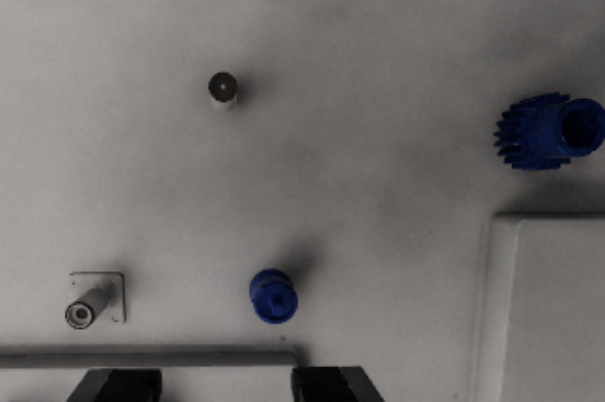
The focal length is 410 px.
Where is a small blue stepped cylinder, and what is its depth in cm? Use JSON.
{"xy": [276, 302], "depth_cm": 11.9}
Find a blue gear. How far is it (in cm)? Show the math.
Location: (546, 133)
Endpoints: (541, 95), (559, 167)
Span in the image = sqrt((559 - 541)^2 + (167 - 95)^2) = 74 px
Actual span ≈ 2.2 cm
Distance from the camera = focal length * actual span / span in the image = 410 * 2.2 / 74 = 12.2 cm
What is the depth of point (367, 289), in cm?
14.0
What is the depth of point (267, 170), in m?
0.132
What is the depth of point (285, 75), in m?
0.128
